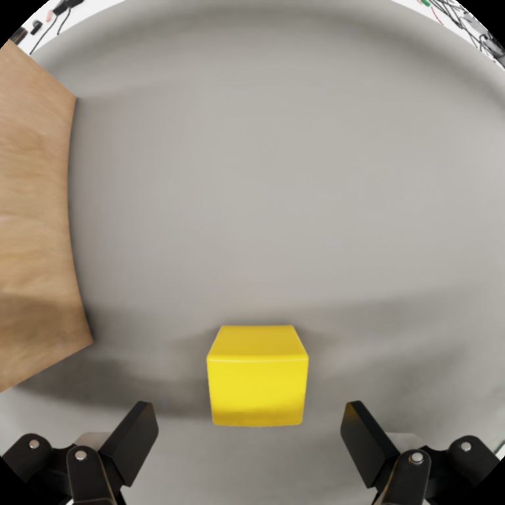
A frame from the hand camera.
the surface at (388, 171) side relative to gripper (left/right) = right
fingertip approach offset of the yellow block (centimetres) = 0.6
fingertip distance (the surface at (243, 25)) (centimetres) = 32.4
